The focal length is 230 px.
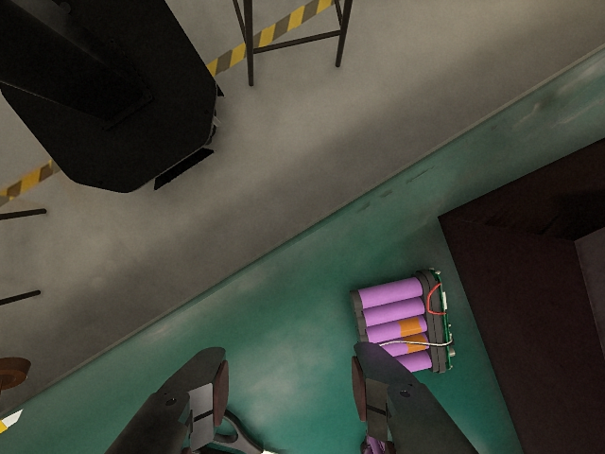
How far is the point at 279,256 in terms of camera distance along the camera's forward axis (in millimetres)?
236

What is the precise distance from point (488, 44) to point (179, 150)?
1.25 meters

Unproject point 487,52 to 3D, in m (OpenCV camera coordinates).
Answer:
(0.736, -0.699, 0.957)

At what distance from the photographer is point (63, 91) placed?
0.48 meters

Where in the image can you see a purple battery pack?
(386, 323)

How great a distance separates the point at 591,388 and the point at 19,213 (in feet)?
4.59

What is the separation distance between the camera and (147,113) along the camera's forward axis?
25.87 inches

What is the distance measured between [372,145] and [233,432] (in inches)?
38.77

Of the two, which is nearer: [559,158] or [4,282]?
[559,158]

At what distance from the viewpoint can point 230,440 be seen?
25.6cm

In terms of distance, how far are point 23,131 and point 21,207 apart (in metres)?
0.29

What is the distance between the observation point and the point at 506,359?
24.5 cm

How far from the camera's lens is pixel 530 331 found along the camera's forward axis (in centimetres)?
19.3

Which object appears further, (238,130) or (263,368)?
(238,130)

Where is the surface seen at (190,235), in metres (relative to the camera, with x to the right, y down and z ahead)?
(-0.479, 0.039, 0.968)

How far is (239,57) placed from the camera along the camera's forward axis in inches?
34.56

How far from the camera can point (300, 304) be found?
9.69 inches

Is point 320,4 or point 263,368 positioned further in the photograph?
point 320,4
